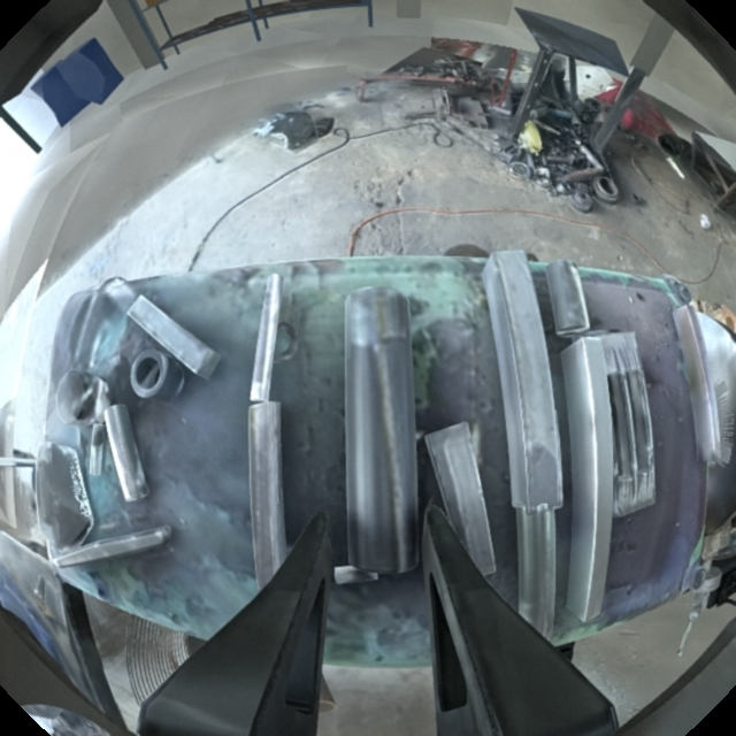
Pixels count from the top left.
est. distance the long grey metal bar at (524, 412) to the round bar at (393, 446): 43 millimeters
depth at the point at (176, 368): 118 millimeters
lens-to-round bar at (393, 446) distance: 95 millimeters
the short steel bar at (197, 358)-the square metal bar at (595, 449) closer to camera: the square metal bar
